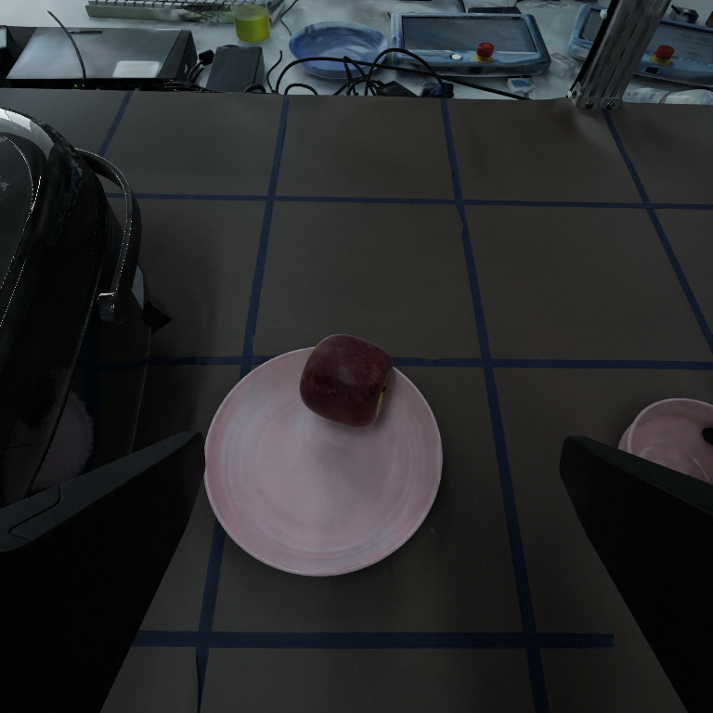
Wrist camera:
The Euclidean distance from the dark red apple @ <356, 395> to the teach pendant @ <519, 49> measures 89.0 cm.
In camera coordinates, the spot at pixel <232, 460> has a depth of 39.7 cm.
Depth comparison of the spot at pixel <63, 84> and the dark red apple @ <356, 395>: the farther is the spot at pixel <63, 84>.
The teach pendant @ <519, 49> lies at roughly 90.2 cm from the camera.
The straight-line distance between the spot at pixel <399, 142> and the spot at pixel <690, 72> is 65.0 cm.
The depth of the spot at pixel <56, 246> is 27.5 cm.
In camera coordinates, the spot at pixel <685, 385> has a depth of 45.7 cm.
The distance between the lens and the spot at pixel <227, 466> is 39.2 cm.
